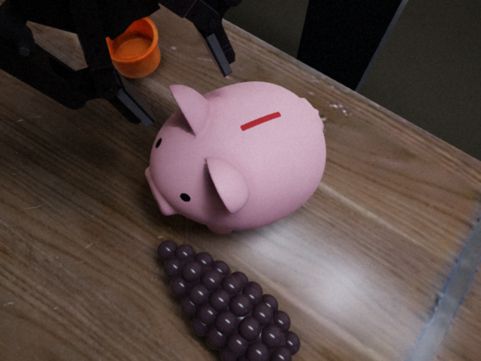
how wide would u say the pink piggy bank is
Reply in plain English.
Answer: Around 12.9 cm across.
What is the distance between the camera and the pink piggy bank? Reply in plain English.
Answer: Depth: 26.7 cm.
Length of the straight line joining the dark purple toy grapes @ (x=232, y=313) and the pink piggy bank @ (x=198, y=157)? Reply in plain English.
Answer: I'd say 11.9 cm.
